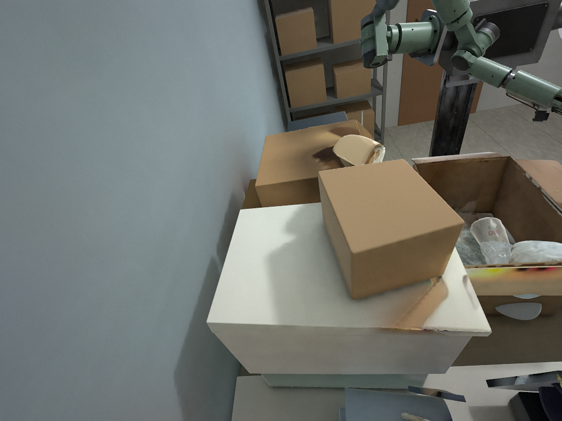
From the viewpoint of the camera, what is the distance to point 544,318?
71.3 centimetres

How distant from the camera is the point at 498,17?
34.48 inches

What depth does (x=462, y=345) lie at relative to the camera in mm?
427

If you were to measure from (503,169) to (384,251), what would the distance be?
2.536ft

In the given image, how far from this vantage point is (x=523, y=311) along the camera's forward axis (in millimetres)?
681

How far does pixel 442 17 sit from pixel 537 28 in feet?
1.59

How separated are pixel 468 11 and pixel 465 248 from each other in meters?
0.67

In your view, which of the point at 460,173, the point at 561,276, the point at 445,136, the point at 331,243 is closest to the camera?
the point at 331,243

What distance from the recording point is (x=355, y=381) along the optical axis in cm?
63.3

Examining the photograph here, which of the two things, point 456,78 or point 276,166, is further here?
point 456,78

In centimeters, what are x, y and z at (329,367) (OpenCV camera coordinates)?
(9.6, 31.1, 54.3)

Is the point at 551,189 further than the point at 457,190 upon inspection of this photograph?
No

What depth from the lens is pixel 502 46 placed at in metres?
0.93

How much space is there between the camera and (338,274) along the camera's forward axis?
468 mm

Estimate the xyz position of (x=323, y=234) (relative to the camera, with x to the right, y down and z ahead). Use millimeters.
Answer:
(83, 48, 536)

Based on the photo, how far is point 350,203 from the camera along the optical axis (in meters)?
0.41

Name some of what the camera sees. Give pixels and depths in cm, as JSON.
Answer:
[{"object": "small brown carton", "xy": [398, 210], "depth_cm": 38.0}, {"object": "big white box", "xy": [264, 320], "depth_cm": 43.2}]

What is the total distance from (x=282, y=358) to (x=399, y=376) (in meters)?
0.27
